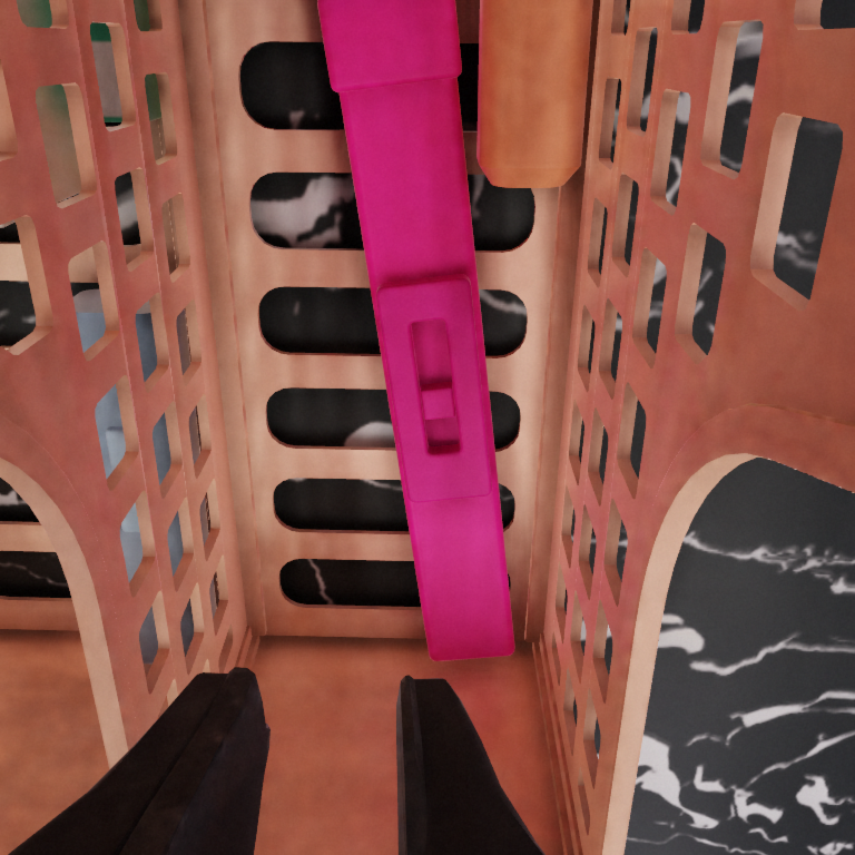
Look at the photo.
What's the horizontal offset of the surface at (720, 703) from the tool tip in this view, in centimetres? No need to be exact. -> right 10 centimetres
What's the horizontal offset of the surface at (600, 297) from the tool tip in this view, in centimetres? No need to be exact. -> right 4 centimetres
What's the horizontal offset of the highlighter at (527, 47) from the tool tip in this view, in centimetres? No need to be exact. -> right 3 centimetres
